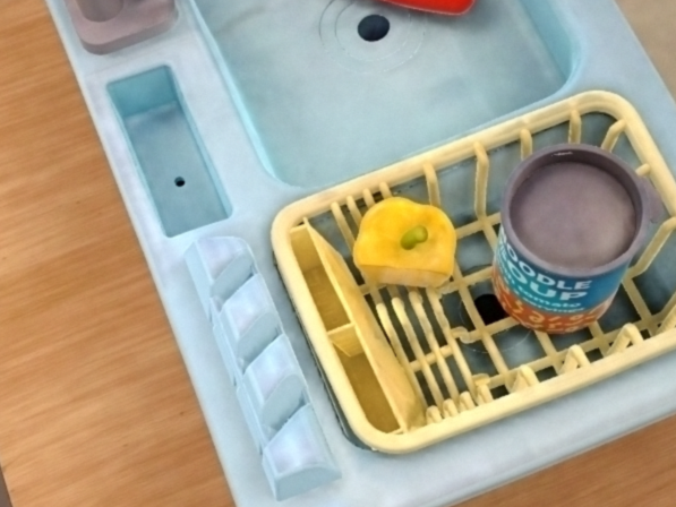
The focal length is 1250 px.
distance from camera to the yellow bell pepper @ (399, 241)? Answer: It's 22.4 in away.
camera to the yellow dish rack @ (340, 319) distance pls Answer: Estimated at 24.0 in.
Camera-to-point (339, 369) range? Answer: Looks like 21.9 in.
Estimate depth: point (532, 449). Answer: It's about 21.5 in away.
